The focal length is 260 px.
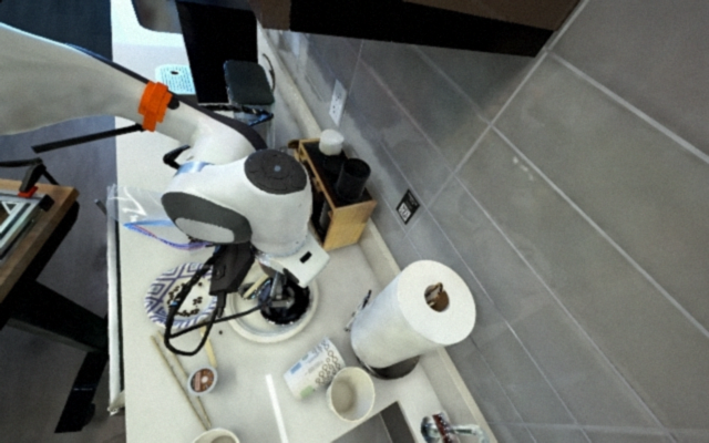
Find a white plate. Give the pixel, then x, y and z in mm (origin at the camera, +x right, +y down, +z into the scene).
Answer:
(255,332), at (-226, 253, 599)

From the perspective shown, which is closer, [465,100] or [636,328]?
[636,328]

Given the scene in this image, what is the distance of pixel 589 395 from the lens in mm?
356

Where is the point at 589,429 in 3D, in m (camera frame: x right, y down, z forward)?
(0.327, 0.289, 0.366)

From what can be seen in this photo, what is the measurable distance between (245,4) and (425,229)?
0.934 metres

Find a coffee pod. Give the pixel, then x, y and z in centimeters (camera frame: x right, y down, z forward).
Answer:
(198, 382), at (-29.5, 30.6, 49.9)

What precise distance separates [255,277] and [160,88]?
0.476 meters

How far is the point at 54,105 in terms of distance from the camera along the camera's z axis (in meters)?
0.271

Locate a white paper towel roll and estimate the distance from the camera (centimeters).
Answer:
(411,320), 38.5 centimeters

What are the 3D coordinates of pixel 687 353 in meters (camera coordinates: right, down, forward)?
(0.339, 0.135, 0.268)

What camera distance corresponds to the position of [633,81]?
26.0 centimetres

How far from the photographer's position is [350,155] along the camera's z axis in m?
0.794

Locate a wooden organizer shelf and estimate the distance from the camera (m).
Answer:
(348, 228), 0.727 m

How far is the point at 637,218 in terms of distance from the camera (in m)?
0.278

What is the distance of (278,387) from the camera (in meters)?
0.567

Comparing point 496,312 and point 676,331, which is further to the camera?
point 496,312

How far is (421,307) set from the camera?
40.1cm

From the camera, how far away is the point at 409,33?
0.754ft

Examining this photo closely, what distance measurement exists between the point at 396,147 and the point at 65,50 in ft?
1.679

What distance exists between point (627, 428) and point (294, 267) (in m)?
0.473

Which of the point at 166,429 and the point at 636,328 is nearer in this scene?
the point at 636,328

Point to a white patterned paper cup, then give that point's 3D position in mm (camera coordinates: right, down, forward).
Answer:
(320,368), at (-70, 302, 542)
